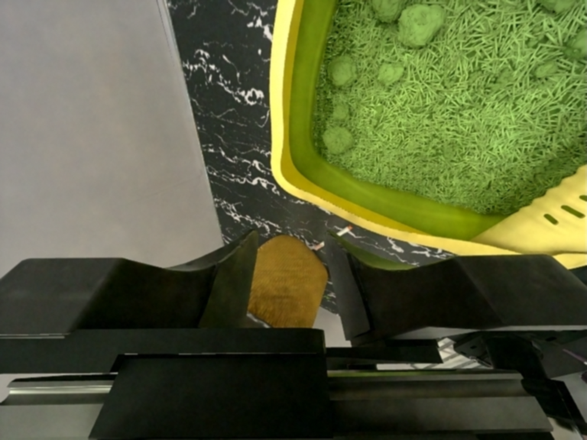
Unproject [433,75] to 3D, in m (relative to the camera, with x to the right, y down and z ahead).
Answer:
(0.150, -0.155, 0.189)

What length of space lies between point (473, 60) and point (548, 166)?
0.148m

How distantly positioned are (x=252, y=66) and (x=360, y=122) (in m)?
0.209

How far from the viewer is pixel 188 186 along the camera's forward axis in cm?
49.0

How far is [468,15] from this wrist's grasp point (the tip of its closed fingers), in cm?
25.2

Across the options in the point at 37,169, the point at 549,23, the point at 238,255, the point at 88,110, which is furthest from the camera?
the point at 88,110

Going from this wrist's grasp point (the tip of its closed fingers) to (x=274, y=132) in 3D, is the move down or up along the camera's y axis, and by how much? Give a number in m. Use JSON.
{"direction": "up", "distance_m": 0.097}

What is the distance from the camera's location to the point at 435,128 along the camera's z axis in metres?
0.212

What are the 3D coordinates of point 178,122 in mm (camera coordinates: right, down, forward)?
(-272, -230, 416)

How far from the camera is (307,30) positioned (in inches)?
7.53

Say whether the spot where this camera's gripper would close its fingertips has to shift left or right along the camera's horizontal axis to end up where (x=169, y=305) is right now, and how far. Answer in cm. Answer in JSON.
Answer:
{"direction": "left", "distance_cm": 3.2}

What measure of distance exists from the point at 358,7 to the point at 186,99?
38.2 cm

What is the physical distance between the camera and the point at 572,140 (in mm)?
179

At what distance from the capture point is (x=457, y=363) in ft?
1.458

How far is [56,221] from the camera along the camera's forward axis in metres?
0.295

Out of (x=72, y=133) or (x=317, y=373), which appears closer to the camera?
(x=317, y=373)

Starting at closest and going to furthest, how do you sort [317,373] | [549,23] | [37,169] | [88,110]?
[317,373], [549,23], [37,169], [88,110]

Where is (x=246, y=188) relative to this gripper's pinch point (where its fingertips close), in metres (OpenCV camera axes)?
(-0.121, -0.089, 0.315)

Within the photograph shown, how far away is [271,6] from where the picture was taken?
0.799 ft

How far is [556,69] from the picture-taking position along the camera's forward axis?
0.157m

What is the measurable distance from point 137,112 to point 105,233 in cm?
25.1

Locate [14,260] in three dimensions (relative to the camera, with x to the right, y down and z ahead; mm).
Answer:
(-427, 62, 270)

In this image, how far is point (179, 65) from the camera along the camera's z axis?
0.366m

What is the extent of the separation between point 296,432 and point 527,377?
0.496m

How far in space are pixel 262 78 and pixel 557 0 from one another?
1.021ft

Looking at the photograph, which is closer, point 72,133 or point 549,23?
point 549,23

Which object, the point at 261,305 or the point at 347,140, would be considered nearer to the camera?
the point at 347,140
